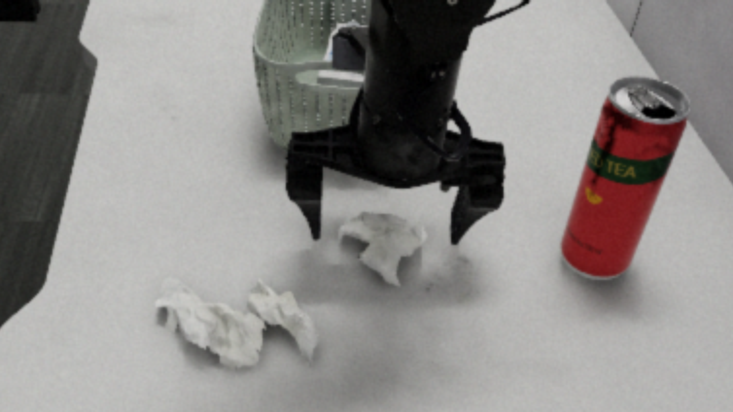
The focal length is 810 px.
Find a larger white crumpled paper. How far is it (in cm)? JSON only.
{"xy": [207, 319], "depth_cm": 53.0}
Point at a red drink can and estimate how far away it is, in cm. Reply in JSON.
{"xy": [613, 230], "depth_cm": 58.1}
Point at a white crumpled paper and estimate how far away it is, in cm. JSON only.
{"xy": [382, 232], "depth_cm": 61.5}
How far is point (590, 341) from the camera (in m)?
0.575
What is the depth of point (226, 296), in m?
0.577
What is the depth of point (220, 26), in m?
0.857
